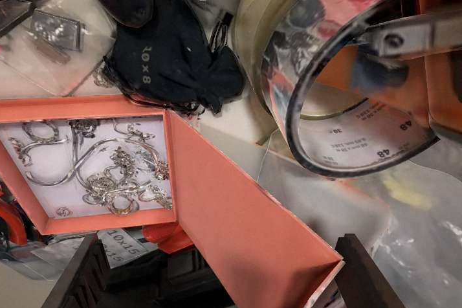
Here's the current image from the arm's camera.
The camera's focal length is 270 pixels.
You point straight at the point at (295, 22) after moving 3 cm right and 9 cm up.
Along the tool axis, the silver jewellery at (152, 169) sits beyond the tool tip by 12 cm.
The silver jewelry at (99, 187) lies at roughly 24 cm from the camera.
